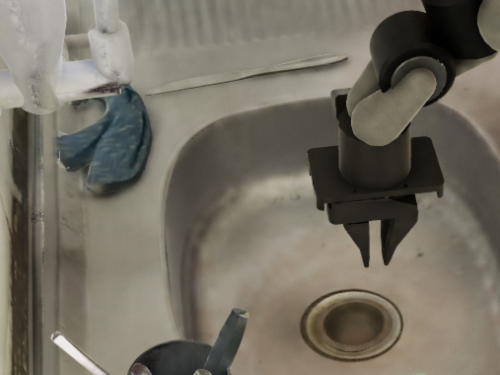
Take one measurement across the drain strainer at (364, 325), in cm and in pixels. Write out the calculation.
Real span ≈ 6.9 cm
Endpoints: (316, 325), (392, 325)
Apparent span = 392 - 316 = 76 px
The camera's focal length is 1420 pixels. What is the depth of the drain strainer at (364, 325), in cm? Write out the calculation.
Depth = focal length · real span / apparent span = 1420 · 6.9 / 76 = 128.9 cm
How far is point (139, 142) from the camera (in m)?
1.309
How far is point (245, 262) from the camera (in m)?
1.351
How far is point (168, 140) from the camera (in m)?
1.323
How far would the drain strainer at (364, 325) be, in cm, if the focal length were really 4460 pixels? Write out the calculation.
Depth = focal length · real span / apparent span = 4460 · 6.9 / 76 = 404.9 cm
